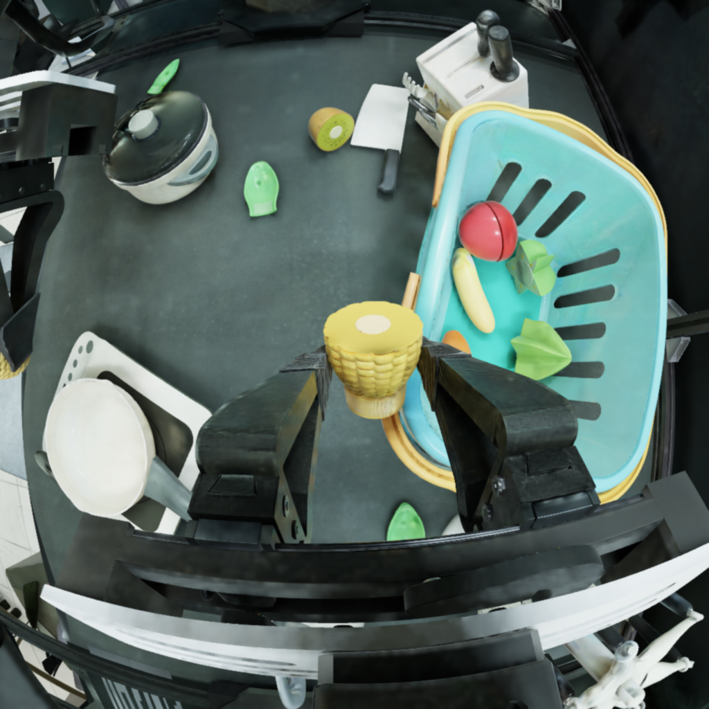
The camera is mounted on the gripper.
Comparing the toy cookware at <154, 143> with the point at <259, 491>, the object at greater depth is the toy cookware at <154, 143>.
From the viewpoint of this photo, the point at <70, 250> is 12.3 inches away.
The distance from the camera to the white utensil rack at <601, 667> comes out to 4.4 inches.
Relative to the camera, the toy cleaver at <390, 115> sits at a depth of 12.9 inches.
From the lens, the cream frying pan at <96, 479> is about 10.2 inches away.
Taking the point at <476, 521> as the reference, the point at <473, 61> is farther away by 4.7 inches.
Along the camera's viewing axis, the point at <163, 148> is 10.0 inches out.
